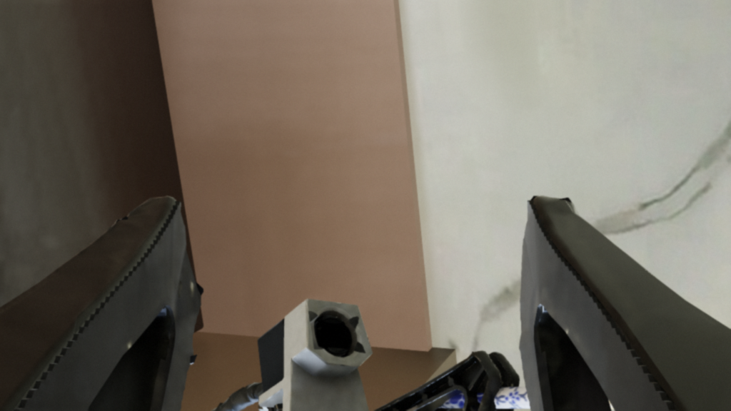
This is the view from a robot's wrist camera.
How far would the fingers have to move in a straight line to touch the point at 294,385? Answer in a sentence. That's about 0.264m.
teleop check: sideways distance from claw to the point at 454,380? Tell me briefly. Roughly 0.033m to the right.
How far is the point at 456,369 displaced sideways from the gripper fingers? Tell me briefly. Something like 0.033m to the right.
Along the approach axis only, how far from the fingertips to the point at 456,369? Tell me briefly. Estimated 0.112m.
From the tips of the fingers, how far forward along the approach axis is the point at 454,380? Tell me briefly. Close to 0.110m.
